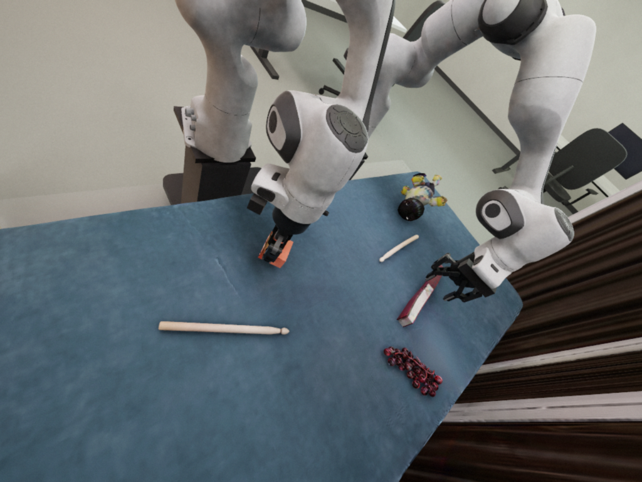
How much distance separates the camera from the dark red folded fan at (417,299)?
A. 36.7 centimetres B. 326.8 centimetres C. 157.7 centimetres D. 76.1 centimetres
D
I want to know how far pixel (281,221) is from the camera.
A. 29.5 centimetres B. 18.3 centimetres C. 11.4 centimetres D. 47.5 centimetres
D
Say how far pixel (527,110) is from pixel (281,221).
A. 53.4 centimetres B. 31.1 centimetres
A
